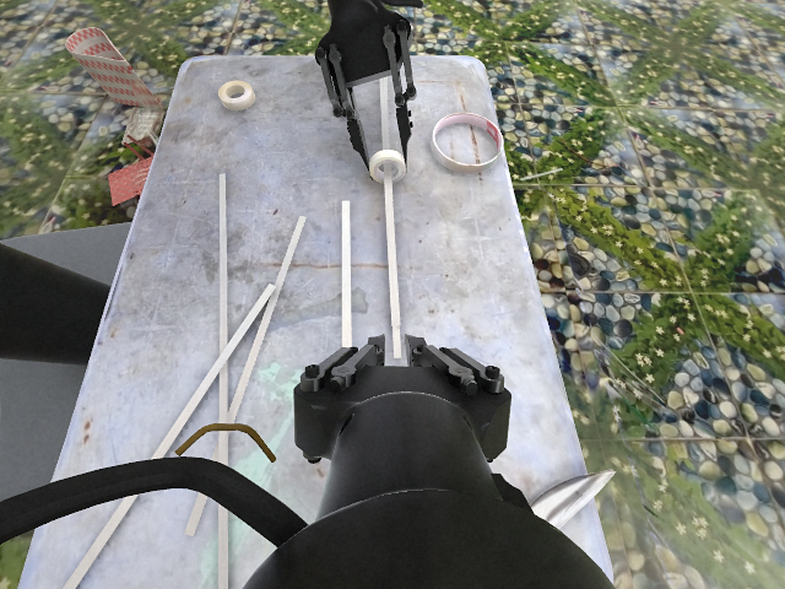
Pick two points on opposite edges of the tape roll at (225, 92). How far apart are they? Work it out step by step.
True size: about 4.5 cm
Edges: (218, 95), (254, 95)
Apparent size = 254 - 218 = 36 px
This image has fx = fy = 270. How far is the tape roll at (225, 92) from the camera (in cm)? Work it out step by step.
Distance = focal length * true size / apparent size = 270 * 4.5 / 36 = 33.8 cm
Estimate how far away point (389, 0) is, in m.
0.213
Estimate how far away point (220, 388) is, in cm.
23.7
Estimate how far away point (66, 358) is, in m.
0.384
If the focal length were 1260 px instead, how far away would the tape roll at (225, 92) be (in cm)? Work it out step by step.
Distance = focal length * true size / apparent size = 1260 * 4.5 / 36 = 157.5 cm
